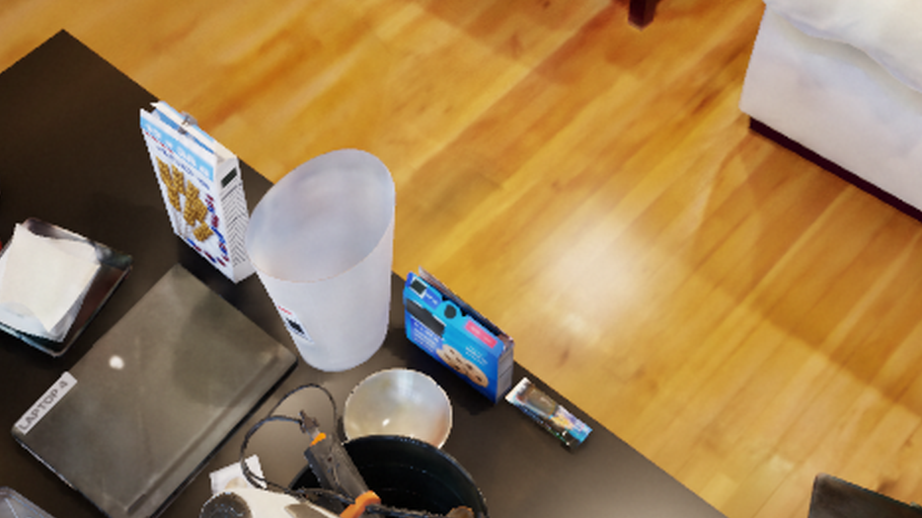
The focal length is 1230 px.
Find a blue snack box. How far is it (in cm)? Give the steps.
Location: (462, 331)
Opposite edges: (402, 292), (511, 378)
Apparent span = sqrt((511 - 402)**2 + (378 - 292)**2) = 139 px
Physical span ~ 21.1 cm
Distance = focal length * physical span / apparent span = 1230 * 21.1 / 139 = 186.7 cm
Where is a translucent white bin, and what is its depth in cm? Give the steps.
Location: (324, 303)
Opposite edges: (249, 259), (392, 259)
Apparent span = 392 - 249 = 143 px
Physical span ~ 21.3 cm
Distance = focal length * physical span / apparent span = 1230 * 21.3 / 143 = 183.2 cm
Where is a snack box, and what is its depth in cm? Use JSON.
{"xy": [196, 157], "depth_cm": 190.6}
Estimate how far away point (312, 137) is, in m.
3.31
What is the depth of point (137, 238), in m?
2.21
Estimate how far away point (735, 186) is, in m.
3.06
